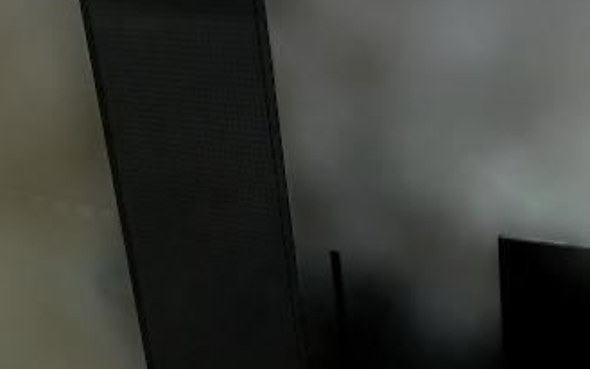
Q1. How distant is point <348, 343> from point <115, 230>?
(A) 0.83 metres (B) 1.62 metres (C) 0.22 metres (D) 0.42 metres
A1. D

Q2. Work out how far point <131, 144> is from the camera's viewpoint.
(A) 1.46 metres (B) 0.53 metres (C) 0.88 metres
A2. A

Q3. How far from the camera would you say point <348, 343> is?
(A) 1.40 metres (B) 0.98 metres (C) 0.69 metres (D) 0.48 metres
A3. A

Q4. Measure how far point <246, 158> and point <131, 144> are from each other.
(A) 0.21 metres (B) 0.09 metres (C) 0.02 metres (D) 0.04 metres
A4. A

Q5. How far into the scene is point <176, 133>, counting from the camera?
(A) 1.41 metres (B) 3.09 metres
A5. A

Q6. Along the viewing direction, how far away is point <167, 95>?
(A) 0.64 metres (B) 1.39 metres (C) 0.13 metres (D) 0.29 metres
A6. B

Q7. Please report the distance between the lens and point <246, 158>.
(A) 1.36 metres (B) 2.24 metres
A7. A

